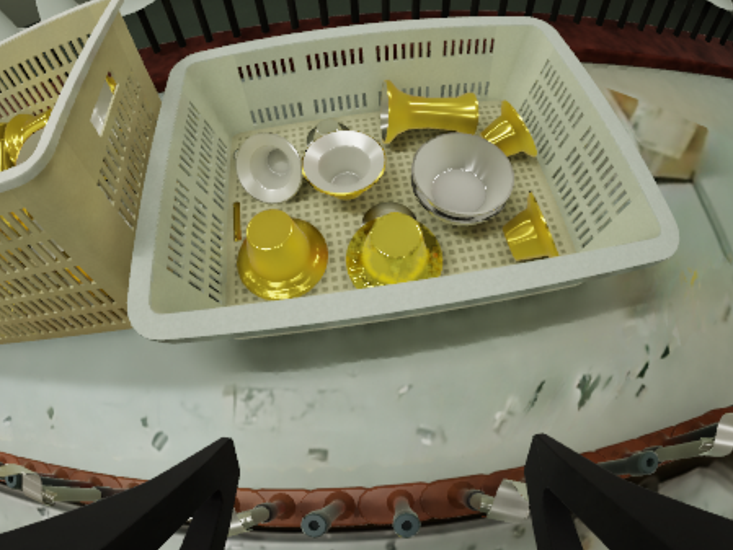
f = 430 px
**Question:** Depth reading at the white crate at (244,317)? I need it in millimetres.
**Answer:** 318 mm.

**Question:** How far off is the silver cup at (276,178) from whoever took this picture? I need it in millimetres.
**Answer:** 519 mm.

**Question:** Quick one: depth of the silver bowl at (480,173)? I need it in millimetres.
**Answer:** 488 mm.

**Question:** How far away does the surface at (420,36) sit from the point where this was shot? I need it in millimetres.
**Answer:** 477 mm.

**Question:** Please compare the beige crate at (71,195) and the surface at (98,77) and say which is nearer to the camera.
**Answer:** The beige crate at (71,195).

